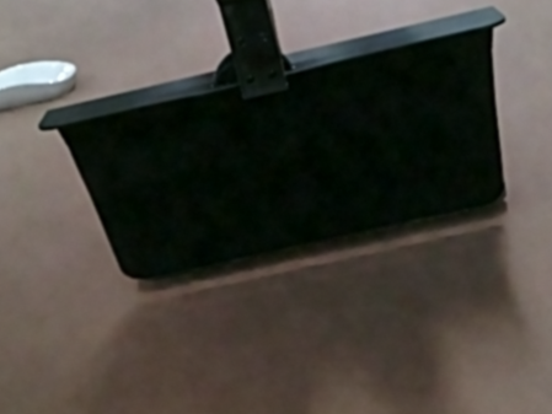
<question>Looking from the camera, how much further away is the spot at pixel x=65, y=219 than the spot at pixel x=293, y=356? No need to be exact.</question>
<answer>Roughly 20 cm</answer>
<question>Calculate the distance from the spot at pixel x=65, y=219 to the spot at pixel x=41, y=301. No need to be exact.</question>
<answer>Roughly 11 cm</answer>
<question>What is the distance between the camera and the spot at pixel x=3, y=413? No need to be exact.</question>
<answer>Roughly 52 cm</answer>
